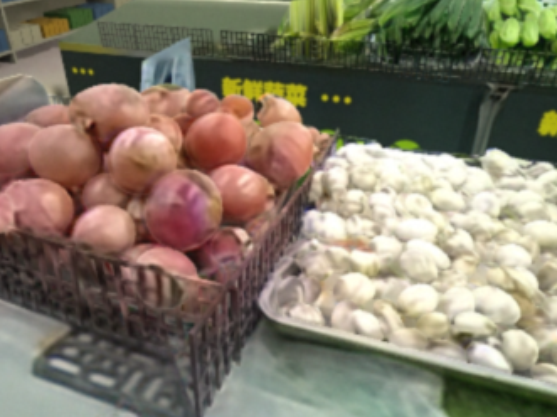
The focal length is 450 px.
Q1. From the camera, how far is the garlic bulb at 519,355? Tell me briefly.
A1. Somewhere near 480 millimetres.

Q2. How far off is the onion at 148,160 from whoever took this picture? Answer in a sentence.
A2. It's roughly 535 millimetres from the lens.

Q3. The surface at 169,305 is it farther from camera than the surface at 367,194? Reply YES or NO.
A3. NO.

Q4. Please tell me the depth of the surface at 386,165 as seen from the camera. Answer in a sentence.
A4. It's roughly 786 millimetres from the lens.

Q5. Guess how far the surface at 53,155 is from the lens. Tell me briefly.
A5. 543 millimetres.

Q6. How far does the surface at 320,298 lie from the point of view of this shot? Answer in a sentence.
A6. The depth is 574 millimetres.

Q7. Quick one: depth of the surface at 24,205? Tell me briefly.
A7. Estimated at 491 millimetres.

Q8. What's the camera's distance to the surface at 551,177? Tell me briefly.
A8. 816 millimetres or so.

